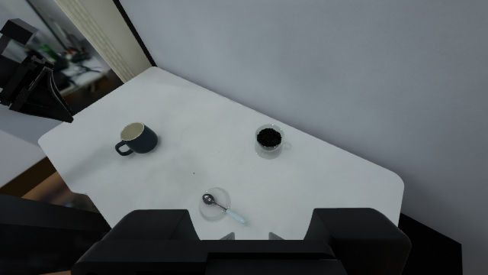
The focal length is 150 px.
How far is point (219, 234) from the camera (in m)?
0.399
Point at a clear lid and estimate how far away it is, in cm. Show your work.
Pixel: (213, 213)
Edge pixels: (198, 205), (231, 205)
Size in the image = 231 − 198 = 33 px
Real size ≈ 8.9 cm
Distance from the camera = focal length × real size ÷ size in the image = 150 × 8.9 ÷ 33 = 40.5 cm
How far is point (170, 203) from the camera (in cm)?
45.5
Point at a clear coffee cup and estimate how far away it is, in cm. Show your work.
Pixel: (265, 151)
Edge pixels: (260, 126), (278, 156)
Size in the image = √((278 − 260)² + (156 − 126)²) = 35 px
Real size ≈ 11.3 cm
Distance from the camera = focal length × real size ÷ size in the image = 150 × 11.3 ÷ 35 = 48.4 cm
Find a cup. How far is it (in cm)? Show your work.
Pixel: (142, 140)
Edge pixels: (133, 122), (137, 153)
Size in the image = √((137 − 133)² + (153 − 122)²) = 31 px
Real size ≈ 11.0 cm
Distance from the camera = focal length × real size ÷ size in the image = 150 × 11.0 ÷ 31 = 53.2 cm
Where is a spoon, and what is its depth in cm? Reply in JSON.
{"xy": [205, 197], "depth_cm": 45.1}
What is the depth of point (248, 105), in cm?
68.0
